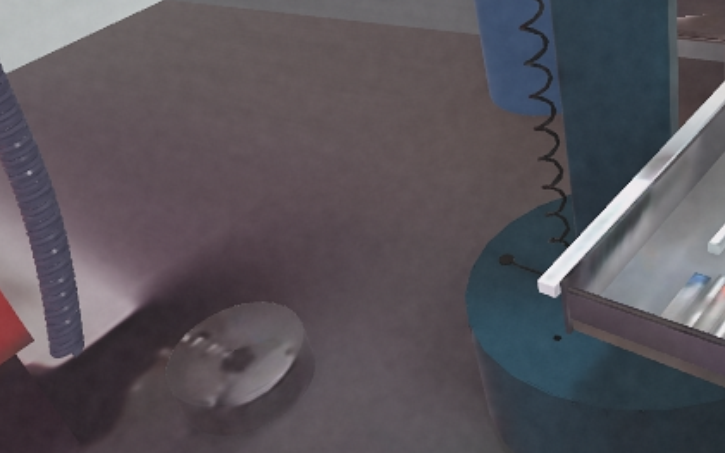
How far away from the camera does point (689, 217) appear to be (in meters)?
0.865

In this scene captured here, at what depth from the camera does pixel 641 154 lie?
1.000 m

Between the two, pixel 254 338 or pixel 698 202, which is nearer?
pixel 698 202

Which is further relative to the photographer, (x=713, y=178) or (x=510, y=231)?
(x=510, y=231)

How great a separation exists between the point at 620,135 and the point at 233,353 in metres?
0.956

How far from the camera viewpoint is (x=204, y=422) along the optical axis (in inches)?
60.87

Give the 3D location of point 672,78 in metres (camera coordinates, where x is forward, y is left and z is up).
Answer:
(0.968, -0.407, 0.194)

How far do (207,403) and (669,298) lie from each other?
1005 mm

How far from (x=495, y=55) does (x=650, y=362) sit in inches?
55.60

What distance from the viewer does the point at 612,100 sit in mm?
971

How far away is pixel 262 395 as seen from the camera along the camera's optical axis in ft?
4.953

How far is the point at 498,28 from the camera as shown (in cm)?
220.6

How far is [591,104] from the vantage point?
986 millimetres

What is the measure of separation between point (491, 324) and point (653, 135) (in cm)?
40.7

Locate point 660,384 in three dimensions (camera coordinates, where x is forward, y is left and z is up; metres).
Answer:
(1.031, -0.416, -0.221)

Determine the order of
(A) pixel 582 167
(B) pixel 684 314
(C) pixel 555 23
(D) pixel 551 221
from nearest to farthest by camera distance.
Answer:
(B) pixel 684 314 → (C) pixel 555 23 → (A) pixel 582 167 → (D) pixel 551 221

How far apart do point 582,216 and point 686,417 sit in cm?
31.4

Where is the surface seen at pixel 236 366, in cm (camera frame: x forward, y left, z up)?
(157.9, 25.7, -28.7)

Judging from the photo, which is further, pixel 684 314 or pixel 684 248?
pixel 684 248

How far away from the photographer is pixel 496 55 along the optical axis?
227.7cm

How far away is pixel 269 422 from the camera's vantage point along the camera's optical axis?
1.546 meters

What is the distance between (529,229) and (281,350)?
572 millimetres

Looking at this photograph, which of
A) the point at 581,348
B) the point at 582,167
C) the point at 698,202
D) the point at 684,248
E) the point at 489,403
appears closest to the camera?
the point at 684,248
